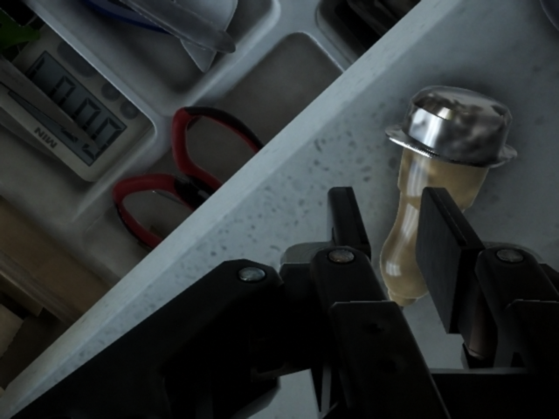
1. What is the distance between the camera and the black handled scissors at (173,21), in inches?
13.2 inches
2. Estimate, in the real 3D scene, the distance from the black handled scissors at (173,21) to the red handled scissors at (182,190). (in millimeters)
90 millimeters
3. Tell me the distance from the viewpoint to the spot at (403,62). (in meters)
0.232 meters
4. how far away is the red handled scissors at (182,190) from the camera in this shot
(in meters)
0.361 meters
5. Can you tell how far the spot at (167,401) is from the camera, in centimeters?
9.1 centimeters
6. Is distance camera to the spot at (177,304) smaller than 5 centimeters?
no
